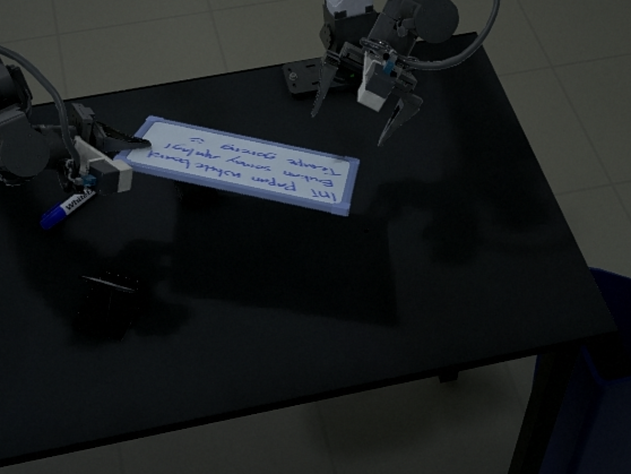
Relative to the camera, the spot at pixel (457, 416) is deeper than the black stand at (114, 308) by 0.75 m.
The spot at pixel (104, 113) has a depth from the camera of 1.87 m.
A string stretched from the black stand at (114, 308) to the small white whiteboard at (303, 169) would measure 0.33 m.
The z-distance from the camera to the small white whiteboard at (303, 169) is 1.57 m.
